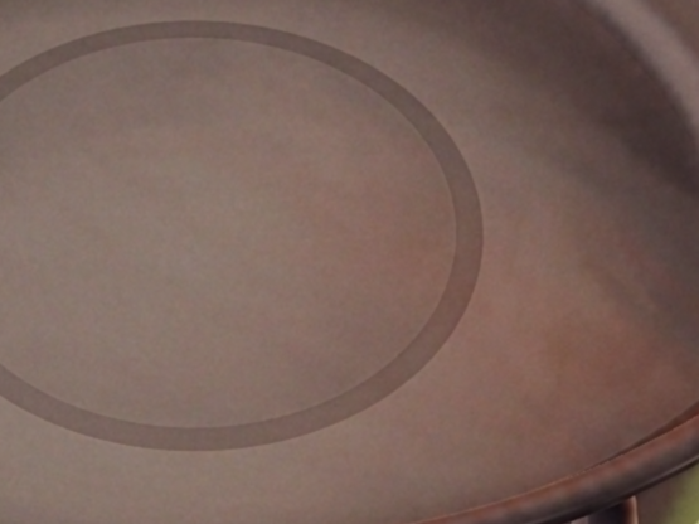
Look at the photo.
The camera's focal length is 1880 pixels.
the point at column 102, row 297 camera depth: 135 millimeters
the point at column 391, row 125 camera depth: 148 millimeters
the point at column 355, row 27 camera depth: 155 millimeters
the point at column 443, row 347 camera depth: 134 millimeters
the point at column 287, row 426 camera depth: 128 millimeters
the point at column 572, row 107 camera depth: 150 millimeters
